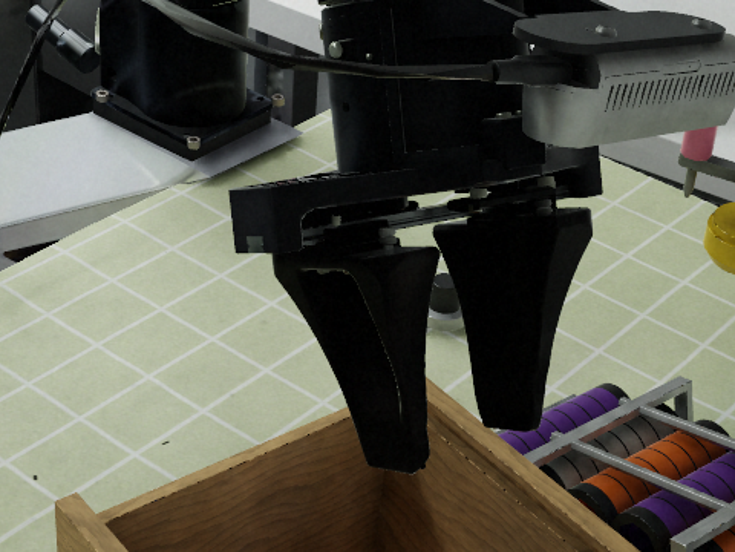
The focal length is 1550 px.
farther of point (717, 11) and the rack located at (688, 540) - Point (717, 11).
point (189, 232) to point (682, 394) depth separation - 198 mm.
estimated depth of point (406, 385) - 458 mm.
